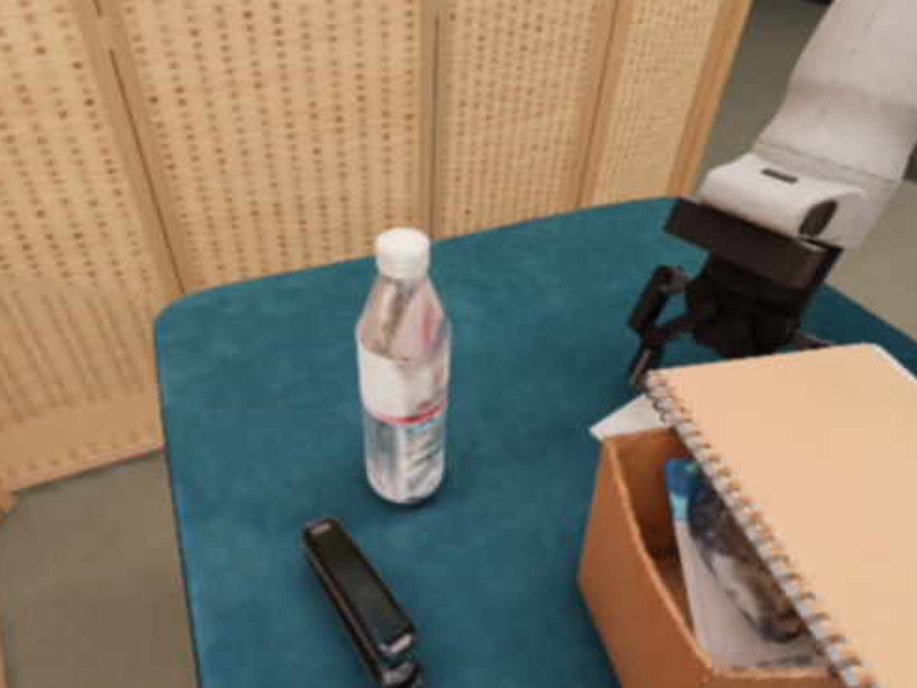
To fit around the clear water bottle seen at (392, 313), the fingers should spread 5.7 centimetres.
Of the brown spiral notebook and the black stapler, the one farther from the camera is the black stapler.
